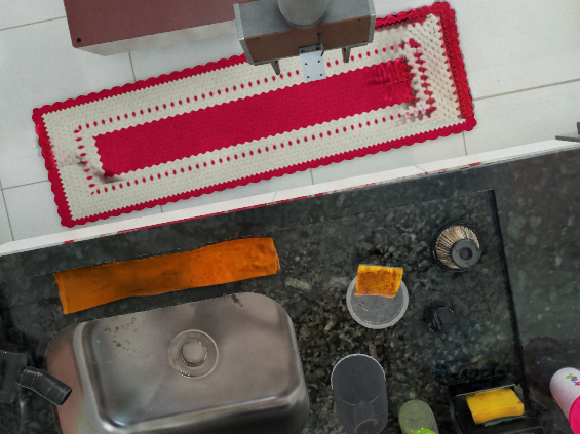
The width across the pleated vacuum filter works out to 0.09 meters.
